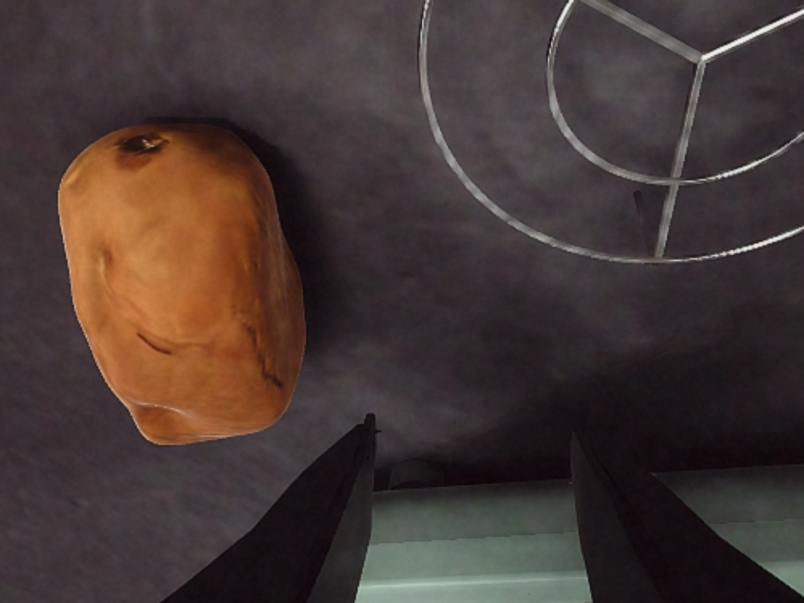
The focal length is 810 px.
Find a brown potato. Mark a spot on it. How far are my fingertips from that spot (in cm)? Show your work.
Where the fingertips would meet: at (473, 440), depth ~ 14.4 cm
Brown potato: at (200, 245), depth ~ 17.9 cm
Ahead = object depth - fingertip depth = 17.9 - 14.4 = 3.5 cm
Right of the fingertips ~ -5.9 cm
Down from the fingertips ~ -3.4 cm
Total distance = sqrt(ahead**2 + right**2 + down**2) = sqrt(3.5**2 + (-5.9)**2 + (-3.4)**2) = 7.7 cm
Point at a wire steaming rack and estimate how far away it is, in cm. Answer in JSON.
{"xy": [654, 34], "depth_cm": 15.6}
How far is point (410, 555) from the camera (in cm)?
26.7
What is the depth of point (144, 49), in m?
0.193
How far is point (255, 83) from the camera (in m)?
0.199
